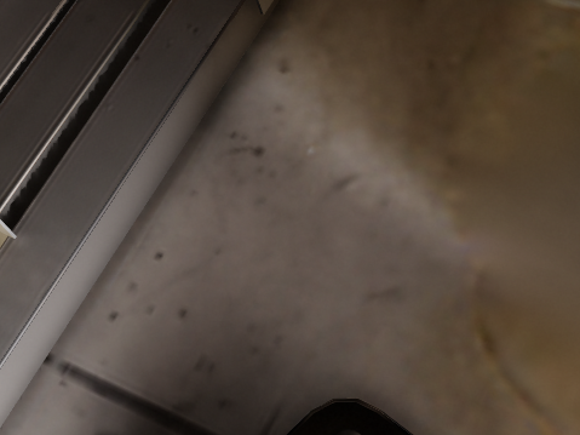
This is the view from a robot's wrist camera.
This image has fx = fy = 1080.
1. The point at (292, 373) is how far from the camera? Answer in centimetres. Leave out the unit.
33.8
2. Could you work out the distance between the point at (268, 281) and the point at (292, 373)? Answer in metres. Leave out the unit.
0.031
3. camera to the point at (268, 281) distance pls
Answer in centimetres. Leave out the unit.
35.1
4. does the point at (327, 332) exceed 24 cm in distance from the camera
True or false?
True
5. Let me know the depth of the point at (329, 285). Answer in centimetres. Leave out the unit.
34.6
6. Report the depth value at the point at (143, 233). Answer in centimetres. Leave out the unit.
36.4
